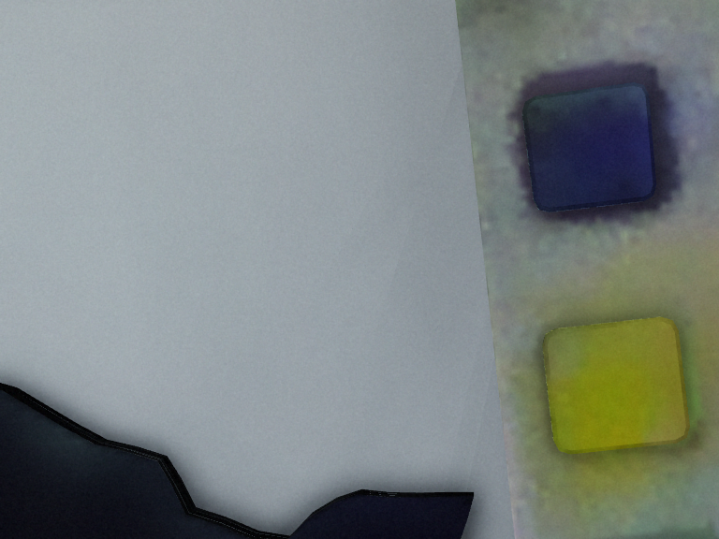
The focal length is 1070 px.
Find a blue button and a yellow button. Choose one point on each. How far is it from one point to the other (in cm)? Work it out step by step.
Blue button: at (584, 149), depth: about 21.3 cm
Yellow button: at (592, 363), depth: about 21.3 cm
Offset across the image: about 4.3 cm
Depth offset = 21.3 - 21.3 = 0.0 cm
Total distance = sqrt(offset across the image^2 + depth offset^2) = sqrt(4.3^2 + 0.0^2) = 4.3 cm
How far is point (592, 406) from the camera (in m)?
0.213
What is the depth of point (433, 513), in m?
0.211
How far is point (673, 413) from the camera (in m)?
0.213
